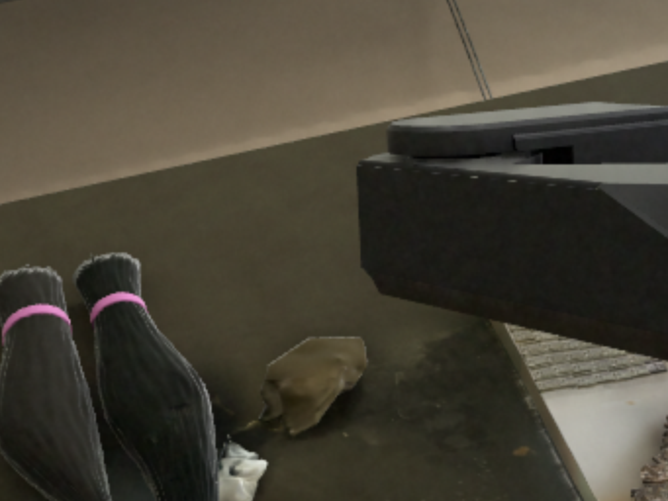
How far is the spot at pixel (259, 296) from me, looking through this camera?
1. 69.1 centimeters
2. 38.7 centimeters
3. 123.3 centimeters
3
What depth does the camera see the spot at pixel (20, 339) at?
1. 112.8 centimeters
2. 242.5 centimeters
1
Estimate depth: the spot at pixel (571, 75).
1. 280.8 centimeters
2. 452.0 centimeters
1
